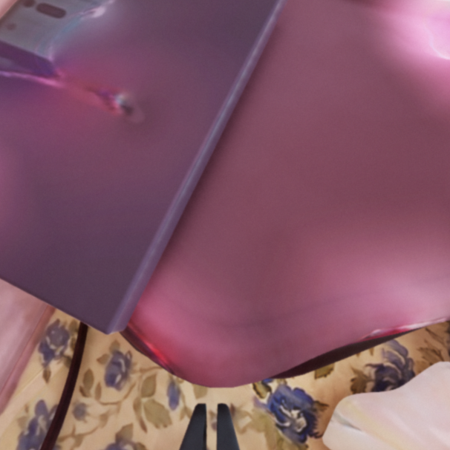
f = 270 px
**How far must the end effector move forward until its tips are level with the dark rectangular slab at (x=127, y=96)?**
About 4.5 centimeters.

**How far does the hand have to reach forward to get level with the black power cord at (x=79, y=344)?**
About 5.7 centimeters.

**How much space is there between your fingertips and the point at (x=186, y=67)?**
About 12.5 centimeters.

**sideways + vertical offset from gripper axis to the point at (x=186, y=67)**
Left by 1.0 centimeters, up by 11.3 centimeters.

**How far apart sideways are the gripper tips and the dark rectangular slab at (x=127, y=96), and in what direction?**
Left by 3.2 centimeters.

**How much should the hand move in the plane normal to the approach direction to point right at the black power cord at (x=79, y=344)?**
Left by 7.9 centimeters, down by 2.9 centimeters.

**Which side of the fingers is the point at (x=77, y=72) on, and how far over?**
Left by 5.3 centimeters.

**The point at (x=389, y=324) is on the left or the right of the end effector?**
Right.

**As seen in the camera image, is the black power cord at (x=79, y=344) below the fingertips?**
No.

